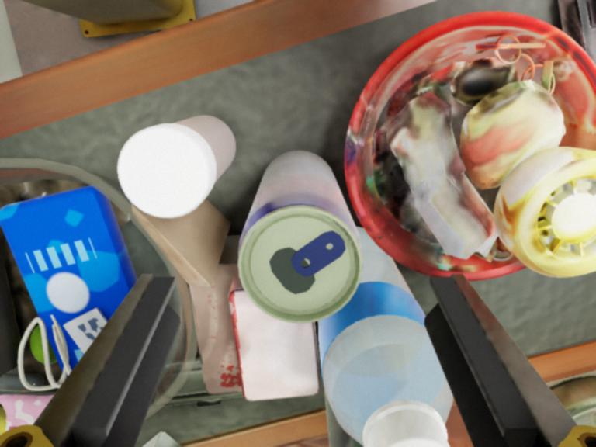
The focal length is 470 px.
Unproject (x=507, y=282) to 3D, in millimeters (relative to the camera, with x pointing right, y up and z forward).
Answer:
(175, -49, 397)

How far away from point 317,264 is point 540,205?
0.518ft

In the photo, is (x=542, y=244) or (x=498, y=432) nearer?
(x=498, y=432)

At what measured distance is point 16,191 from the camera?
1.097 ft

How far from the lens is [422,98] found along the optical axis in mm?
290

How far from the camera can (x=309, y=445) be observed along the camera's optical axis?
1.452ft

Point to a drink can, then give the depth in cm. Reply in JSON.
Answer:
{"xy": [299, 245], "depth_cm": 20.7}

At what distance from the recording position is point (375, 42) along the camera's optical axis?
34.5cm

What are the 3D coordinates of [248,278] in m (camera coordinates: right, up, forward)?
(-0.022, -0.025, 0.212)

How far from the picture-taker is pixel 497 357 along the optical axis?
0.129m

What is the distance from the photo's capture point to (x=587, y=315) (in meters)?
0.406

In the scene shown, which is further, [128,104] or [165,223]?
[128,104]

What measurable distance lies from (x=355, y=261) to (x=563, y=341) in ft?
0.986

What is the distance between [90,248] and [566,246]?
12.08 inches

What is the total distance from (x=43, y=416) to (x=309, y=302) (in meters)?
0.123

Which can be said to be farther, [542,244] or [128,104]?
[128,104]

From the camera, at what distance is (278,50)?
346 mm

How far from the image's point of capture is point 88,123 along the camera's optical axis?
14.17 inches
